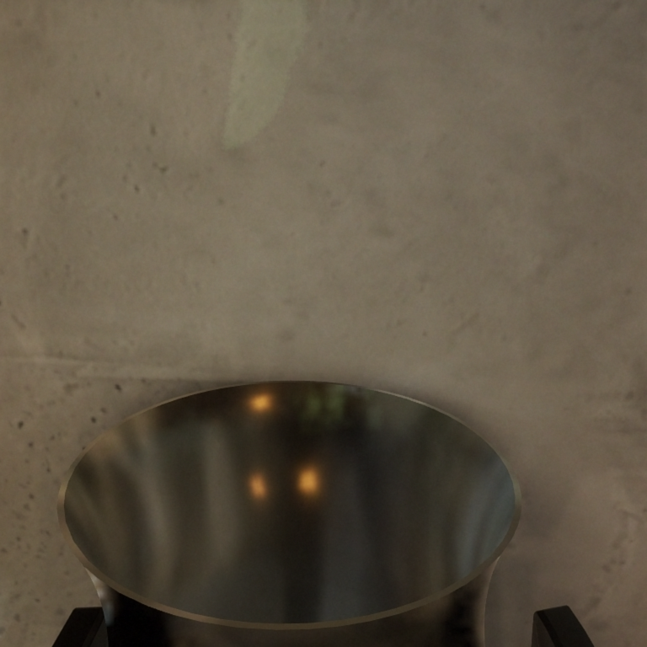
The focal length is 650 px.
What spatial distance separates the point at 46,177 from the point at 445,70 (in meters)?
0.09

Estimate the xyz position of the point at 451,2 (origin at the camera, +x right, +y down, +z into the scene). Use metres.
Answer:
(0.024, -0.060, 0.122)

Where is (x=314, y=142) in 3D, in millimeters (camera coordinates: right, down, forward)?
(-2, -37, 133)

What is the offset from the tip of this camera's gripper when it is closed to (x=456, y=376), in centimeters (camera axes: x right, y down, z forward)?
(3.0, -5.1, 0.1)

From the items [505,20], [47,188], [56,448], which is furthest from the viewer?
[56,448]

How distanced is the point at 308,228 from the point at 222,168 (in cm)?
2.2

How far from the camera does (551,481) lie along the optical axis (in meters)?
0.15

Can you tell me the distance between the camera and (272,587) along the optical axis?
0.16 meters

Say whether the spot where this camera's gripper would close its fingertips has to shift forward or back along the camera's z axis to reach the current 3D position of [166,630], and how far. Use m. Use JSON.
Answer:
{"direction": "back", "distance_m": 0.061}

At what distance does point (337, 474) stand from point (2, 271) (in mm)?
91

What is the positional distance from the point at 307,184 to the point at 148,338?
0.05 metres

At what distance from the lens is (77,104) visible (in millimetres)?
136

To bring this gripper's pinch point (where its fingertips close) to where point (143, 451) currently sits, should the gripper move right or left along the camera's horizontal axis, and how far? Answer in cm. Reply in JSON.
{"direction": "left", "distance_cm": 3.6}

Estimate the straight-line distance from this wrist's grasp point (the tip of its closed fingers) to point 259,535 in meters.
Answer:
0.02

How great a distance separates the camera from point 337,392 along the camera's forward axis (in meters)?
0.15

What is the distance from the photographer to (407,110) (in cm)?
12.9

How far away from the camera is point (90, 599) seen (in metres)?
0.18

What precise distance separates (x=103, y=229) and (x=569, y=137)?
100 millimetres

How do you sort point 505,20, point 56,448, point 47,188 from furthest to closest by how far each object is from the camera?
point 56,448 → point 47,188 → point 505,20

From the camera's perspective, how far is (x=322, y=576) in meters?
0.16

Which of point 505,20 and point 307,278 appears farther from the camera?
point 307,278

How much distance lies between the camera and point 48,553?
6.93 inches

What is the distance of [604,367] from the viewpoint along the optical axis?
0.14 meters

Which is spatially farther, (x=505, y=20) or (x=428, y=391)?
(x=428, y=391)

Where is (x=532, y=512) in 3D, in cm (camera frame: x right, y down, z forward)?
(5.0, 4.5, 15.5)

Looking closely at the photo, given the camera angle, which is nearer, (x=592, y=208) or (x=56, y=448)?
(x=592, y=208)

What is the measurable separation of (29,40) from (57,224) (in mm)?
38
